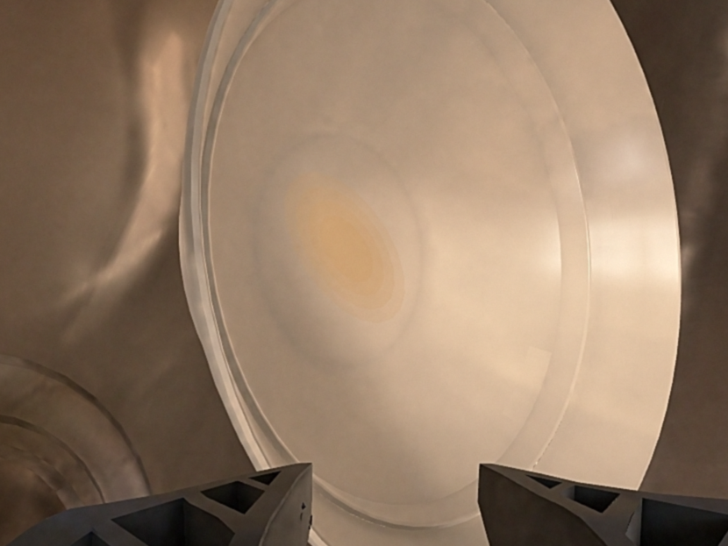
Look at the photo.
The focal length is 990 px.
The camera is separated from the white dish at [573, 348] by 301 mm.
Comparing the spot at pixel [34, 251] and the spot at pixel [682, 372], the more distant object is the spot at pixel [682, 372].
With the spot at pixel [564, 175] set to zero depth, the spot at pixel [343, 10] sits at -50 mm.
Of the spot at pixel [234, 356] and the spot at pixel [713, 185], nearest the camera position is the spot at pixel [234, 356].
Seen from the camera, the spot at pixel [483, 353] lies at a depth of 300 mm.
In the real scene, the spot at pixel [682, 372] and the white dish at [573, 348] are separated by 146 mm, point to point.
